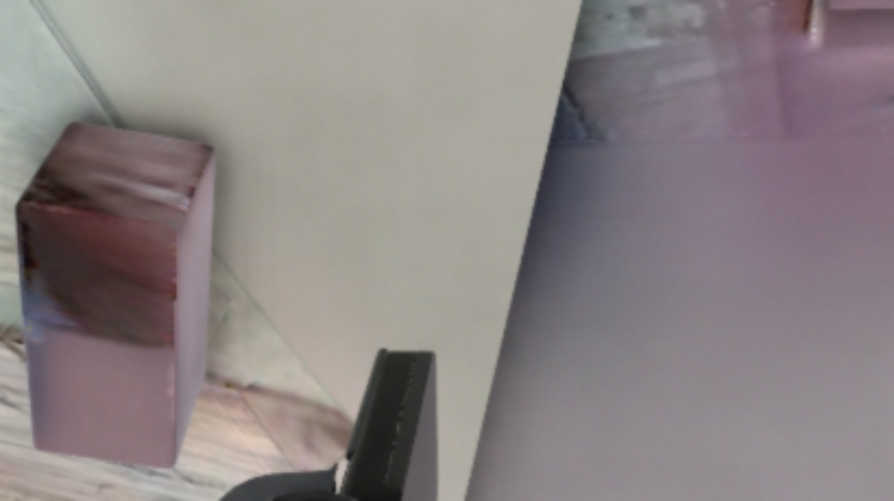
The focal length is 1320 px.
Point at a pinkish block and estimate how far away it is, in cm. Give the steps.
Location: (142, 375)
Edge pixels: (102, 461), (118, 128)
Span in the image = √((118 − 102)² + (461 − 128)²) = 333 px
Actual span ≈ 10.5 cm
Depth = focal length × actual span ÷ span in the image = 1320 × 10.5 ÷ 333 = 41.6 cm
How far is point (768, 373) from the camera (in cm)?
48.6
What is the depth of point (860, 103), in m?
0.42
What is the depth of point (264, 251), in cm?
43.2
